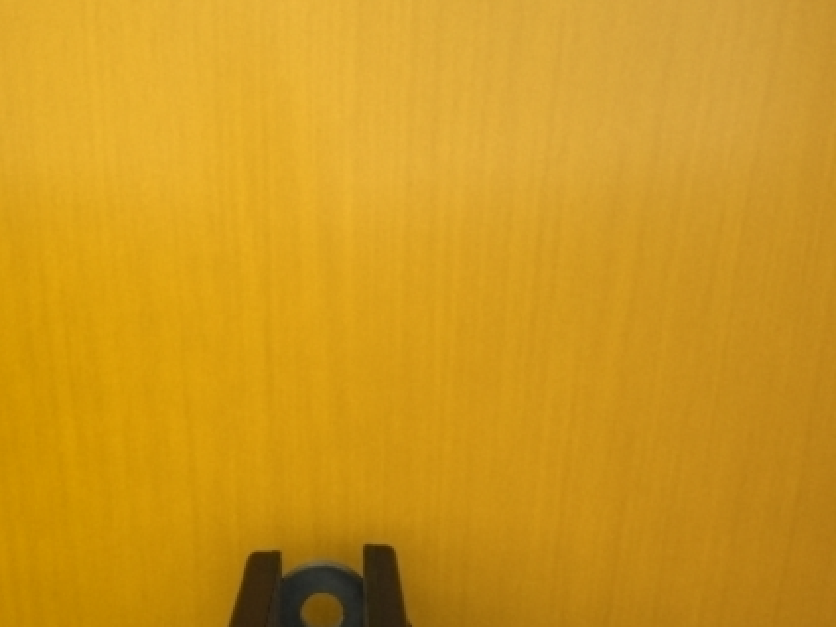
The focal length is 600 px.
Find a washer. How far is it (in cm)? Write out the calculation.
Pixel: (344, 582)
Edge pixels: (282, 611), (362, 611)
Size in pixels = 362 - 282 = 80 px
True size ≈ 1.6 cm
Distance = focal length × true size / size in pixels = 600 × 1.6 / 80 = 12.0 cm
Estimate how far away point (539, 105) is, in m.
0.129
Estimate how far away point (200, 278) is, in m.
0.134
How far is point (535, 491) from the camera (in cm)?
13.8
